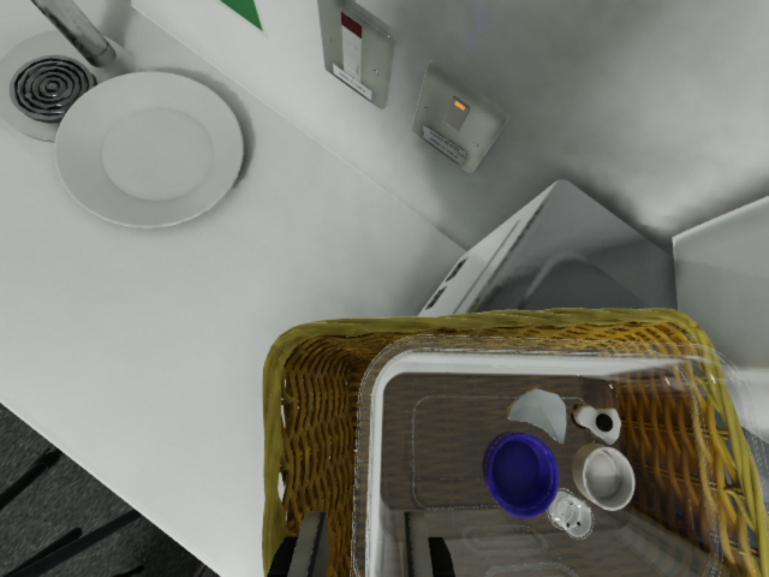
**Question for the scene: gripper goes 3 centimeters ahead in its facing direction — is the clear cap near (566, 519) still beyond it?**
yes

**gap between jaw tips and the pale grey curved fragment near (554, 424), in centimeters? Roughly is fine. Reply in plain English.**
Straight-line range from the fingertips to the pale grey curved fragment near (554, 424): 12 centimeters.

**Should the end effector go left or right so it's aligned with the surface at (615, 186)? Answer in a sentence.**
To center on the surface at (615, 186), the arm must translate right.

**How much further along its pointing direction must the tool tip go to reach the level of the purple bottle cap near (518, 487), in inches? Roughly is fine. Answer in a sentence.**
For the fingertips to be even with the purple bottle cap near (518, 487), the arm must advance 2 inches.

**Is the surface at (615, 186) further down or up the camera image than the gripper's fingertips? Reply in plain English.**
In the camera image, the surface at (615, 186) appears further up.

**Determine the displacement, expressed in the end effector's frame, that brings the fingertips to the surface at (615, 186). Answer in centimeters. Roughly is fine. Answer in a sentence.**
The fingertips will meet the surface at (615, 186) after a gripper-frame move of 20 centimeters to the right, 13 centimeters up and 19 centimeters forward.

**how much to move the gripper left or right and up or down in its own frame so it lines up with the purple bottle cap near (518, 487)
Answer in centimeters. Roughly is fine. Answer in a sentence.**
The in-plane displacement from the gripper axis to the purple bottle cap near (518, 487) amounts to 8 centimeters to the right and 4 centimeters down.

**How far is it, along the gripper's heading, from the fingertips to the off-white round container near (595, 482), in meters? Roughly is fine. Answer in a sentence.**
Counting only the direction the gripper points, the off-white round container near (595, 482) is ahead of the jaw tips by 0.06 meters.

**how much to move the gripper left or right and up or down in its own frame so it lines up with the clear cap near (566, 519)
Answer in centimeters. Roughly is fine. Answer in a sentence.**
To line the gripper up with the clear cap near (566, 519) in its own frame, it should move 10 centimeters to the right and 5 centimeters down.

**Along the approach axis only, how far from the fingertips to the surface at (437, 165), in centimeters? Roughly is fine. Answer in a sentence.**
In the pointing direction, the distance still to close between the jaws and the surface at (437, 165) is 31 centimeters.

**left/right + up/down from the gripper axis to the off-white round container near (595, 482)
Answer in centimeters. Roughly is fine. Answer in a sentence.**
The in-plane displacement from the gripper axis to the off-white round container near (595, 482) amounts to 13 centimeters to the right and 4 centimeters down.

